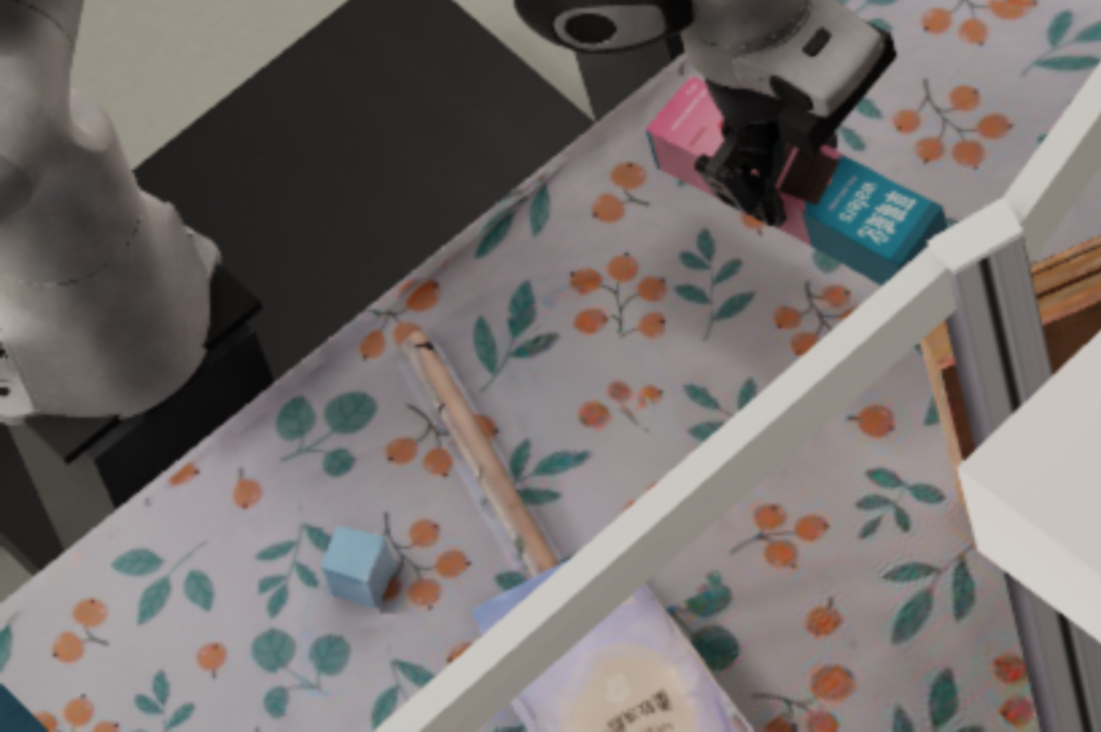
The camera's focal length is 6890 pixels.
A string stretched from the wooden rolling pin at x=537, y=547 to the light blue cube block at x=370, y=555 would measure 0.11 metres.
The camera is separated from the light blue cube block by 4.45 metres.
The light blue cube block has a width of 0.04 metres.
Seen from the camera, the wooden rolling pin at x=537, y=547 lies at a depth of 4.45 metres.
